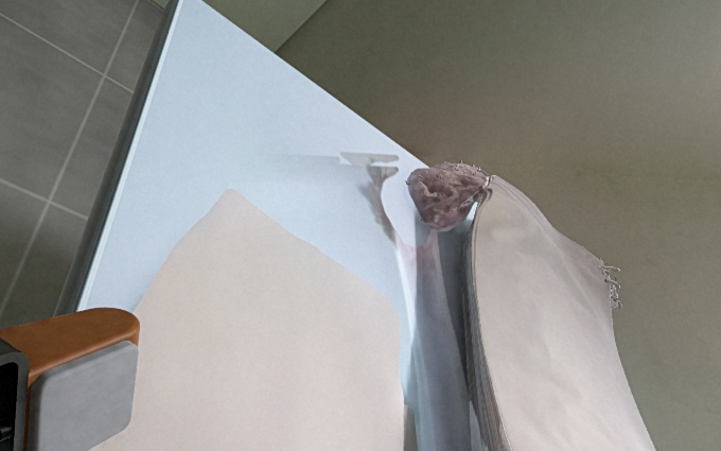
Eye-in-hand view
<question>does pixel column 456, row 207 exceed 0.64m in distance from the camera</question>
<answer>No.</answer>
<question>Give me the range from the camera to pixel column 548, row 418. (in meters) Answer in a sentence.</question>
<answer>I'd estimate 0.323m.</answer>
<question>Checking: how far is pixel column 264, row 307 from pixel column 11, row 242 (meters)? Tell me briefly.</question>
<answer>~0.914m</answer>
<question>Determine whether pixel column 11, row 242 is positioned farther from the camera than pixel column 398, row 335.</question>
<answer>Yes.</answer>
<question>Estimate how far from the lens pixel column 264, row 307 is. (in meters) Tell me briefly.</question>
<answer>0.282m, roughly.</answer>
